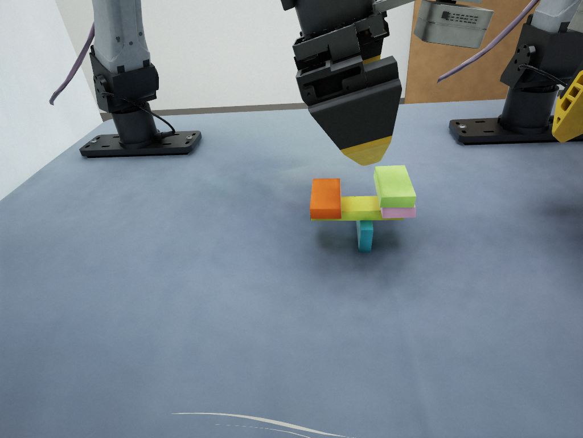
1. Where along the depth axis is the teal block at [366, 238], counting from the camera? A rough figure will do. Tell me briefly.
The teal block at [366, 238] sits 14 inches from the camera.
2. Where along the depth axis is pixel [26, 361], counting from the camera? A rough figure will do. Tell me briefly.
Pixel [26, 361] sits 12 inches from the camera.
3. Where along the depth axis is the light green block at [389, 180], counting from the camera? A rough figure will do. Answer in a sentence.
The light green block at [389, 180] sits 14 inches from the camera.
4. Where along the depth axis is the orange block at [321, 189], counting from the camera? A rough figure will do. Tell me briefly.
The orange block at [321, 189] sits 15 inches from the camera.
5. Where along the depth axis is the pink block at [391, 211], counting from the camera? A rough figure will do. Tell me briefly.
The pink block at [391, 211] sits 13 inches from the camera.
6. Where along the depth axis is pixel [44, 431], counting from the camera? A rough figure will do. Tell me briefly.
Pixel [44, 431] sits 10 inches from the camera.
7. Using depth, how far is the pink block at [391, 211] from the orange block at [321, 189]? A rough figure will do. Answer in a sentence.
Taking depth into account, the pink block at [391, 211] and the orange block at [321, 189] are 3 inches apart.
